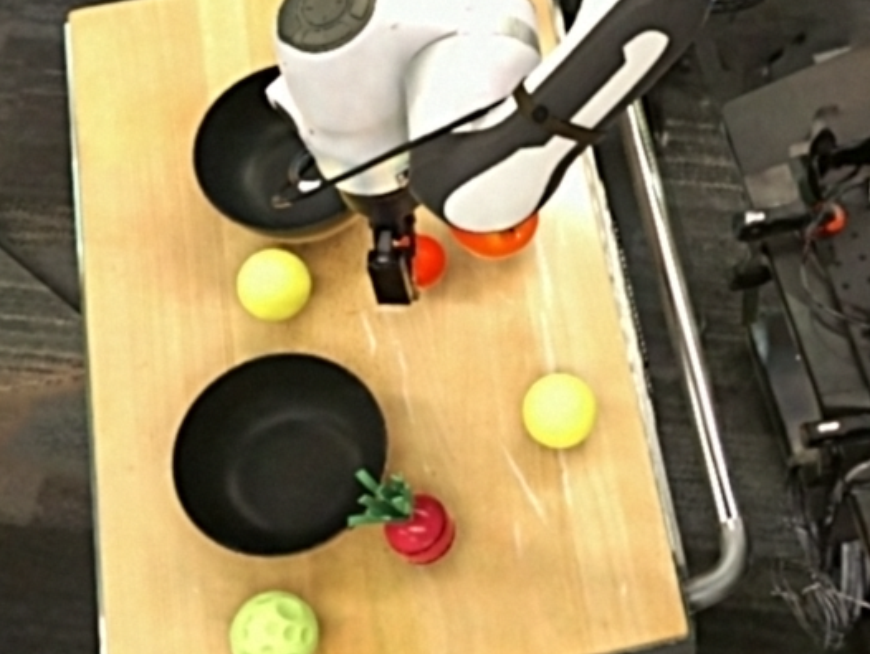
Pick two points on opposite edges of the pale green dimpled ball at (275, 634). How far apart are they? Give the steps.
Actual size ≈ 6.5 cm
Edges: (229, 634), (317, 634)
Size in the image = 317 - 229 = 88 px
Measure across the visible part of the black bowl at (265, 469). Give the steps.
Actual size ≈ 16.9 cm
Edges: (172, 456), (388, 456)
Size in the image = 388 - 172 = 216 px
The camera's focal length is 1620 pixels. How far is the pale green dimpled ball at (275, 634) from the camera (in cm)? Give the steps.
Depth = focal length × actual size / size in the image = 1620 × 6.5 / 88 = 119.7 cm
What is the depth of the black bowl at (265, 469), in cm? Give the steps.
Depth = focal length × actual size / size in the image = 1620 × 16.9 / 216 = 126.7 cm
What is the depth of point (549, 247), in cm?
142.5
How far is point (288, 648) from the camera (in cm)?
121.6
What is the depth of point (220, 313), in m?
1.404
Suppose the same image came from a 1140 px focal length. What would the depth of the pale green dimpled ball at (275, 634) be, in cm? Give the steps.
Depth = focal length × actual size / size in the image = 1140 × 6.5 / 88 = 84.2 cm
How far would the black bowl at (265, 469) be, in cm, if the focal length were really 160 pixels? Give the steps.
Depth = focal length × actual size / size in the image = 160 × 16.9 / 216 = 12.5 cm
